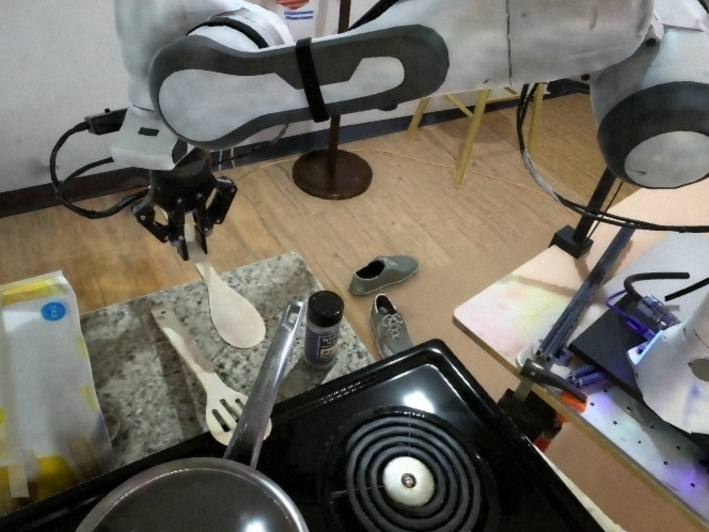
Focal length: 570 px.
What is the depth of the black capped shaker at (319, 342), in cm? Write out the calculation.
Actual span ≈ 4.1 cm
Edges: (304, 340), (336, 345)
Span in the image = √((336 − 304)² + (345 − 340)²) = 32 px
Distance from the camera = focal length × actual span / span in the image = 570 × 4.1 / 32 = 73.0 cm
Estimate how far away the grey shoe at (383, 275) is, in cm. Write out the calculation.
Actual span ≈ 12.1 cm
Edges: (376, 257), (388, 288)
Span in the image = √((388 − 376)² + (288 − 257)²) = 33 px
Distance from the camera = focal length × actual span / span in the image = 570 × 12.1 / 33 = 209.0 cm
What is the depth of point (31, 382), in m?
0.627
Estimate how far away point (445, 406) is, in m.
0.666
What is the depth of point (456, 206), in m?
2.518
